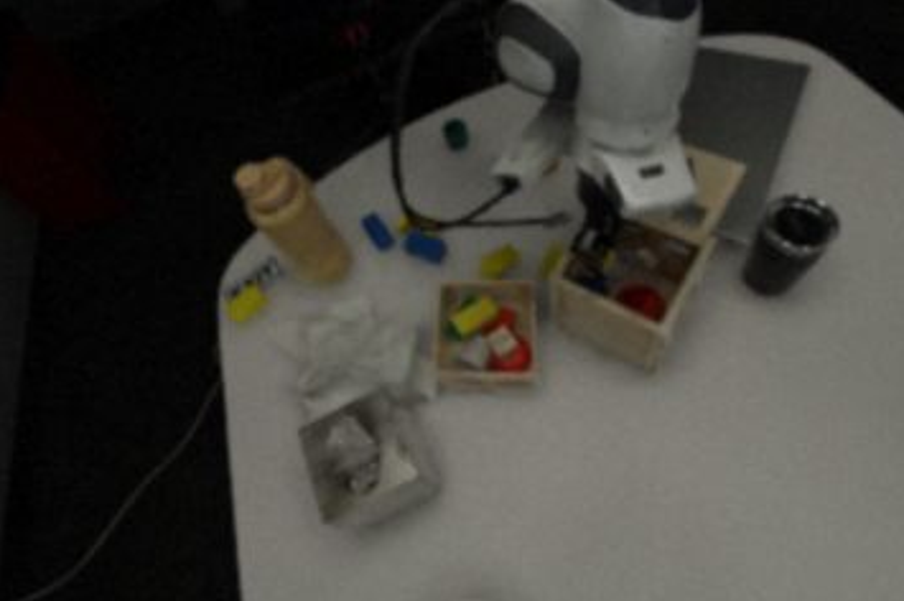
From this vantage point, how far off is the silver tissue box @ (342, 454)? [cm]
Answer: It's roughly 64.2 cm from the lens.
the silver tissue box @ (342, 454), width
[cm]
Answer: About 14.2 cm.
